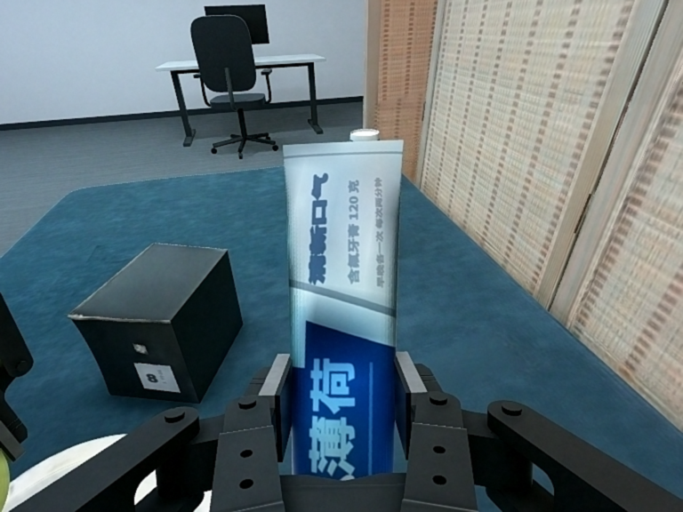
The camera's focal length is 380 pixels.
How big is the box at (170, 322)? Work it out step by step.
Physical size ~ 15.1 cm
Edges: (70, 312), (239, 329)
Apparent size = sqrt((239 - 70)**2 + (329 - 312)**2) = 170 px
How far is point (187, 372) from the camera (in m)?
0.312
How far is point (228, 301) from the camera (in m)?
0.378
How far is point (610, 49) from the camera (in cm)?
35.1
